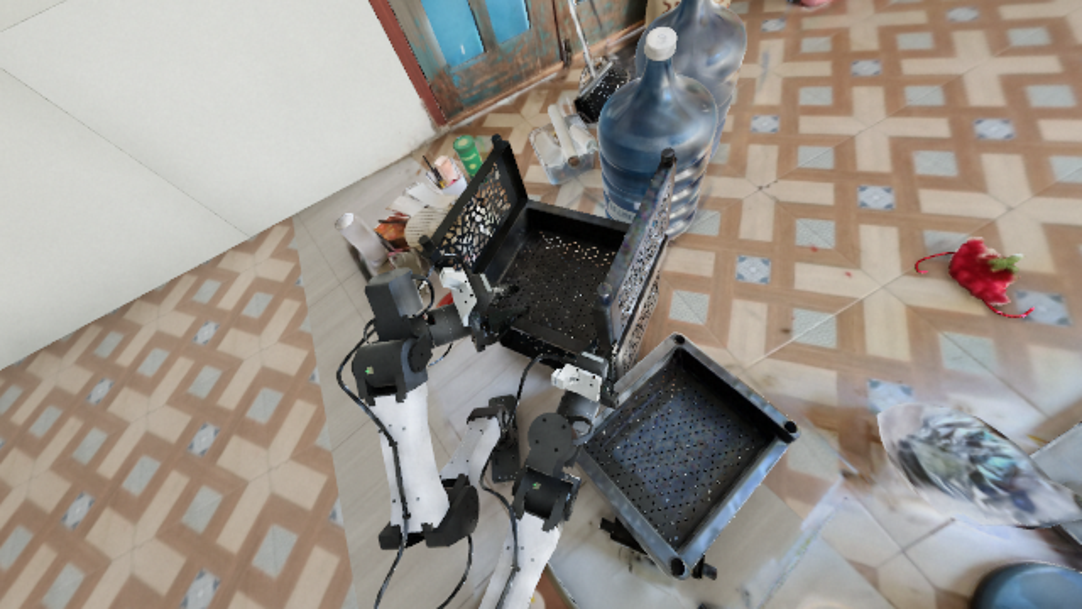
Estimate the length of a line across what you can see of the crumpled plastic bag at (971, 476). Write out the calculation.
Physical span ~ 16.7 cm
Opposite edges: (944, 514), (1003, 434)
Span in the image = sqrt((1003 - 944)**2 + (514 - 434)**2) = 99 px
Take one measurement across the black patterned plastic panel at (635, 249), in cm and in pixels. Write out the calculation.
Physical span ~ 30.2 cm
Opposite edges: (598, 336), (676, 159)
Span in the image = sqrt((676 - 598)**2 + (336 - 159)**2) = 193 px
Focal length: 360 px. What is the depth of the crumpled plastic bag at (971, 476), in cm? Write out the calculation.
Distance from the camera = focal length * physical span / span in the image = 360 * 16.7 / 99 = 60.7 cm
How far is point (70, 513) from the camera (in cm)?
106.7
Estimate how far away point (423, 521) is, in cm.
45.9
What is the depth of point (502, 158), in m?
0.754
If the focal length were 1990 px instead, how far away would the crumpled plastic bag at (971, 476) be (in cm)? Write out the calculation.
Distance from the camera = focal length * physical span / span in the image = 1990 * 16.7 / 99 = 335.7 cm
